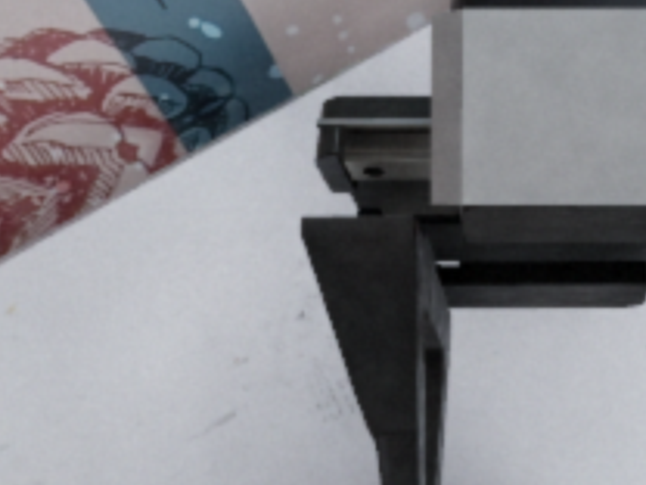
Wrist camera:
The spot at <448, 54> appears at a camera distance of four inches.
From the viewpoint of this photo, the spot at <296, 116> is twenty-three inches away.
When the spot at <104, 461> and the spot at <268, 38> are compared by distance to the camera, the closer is the spot at <104, 461>.
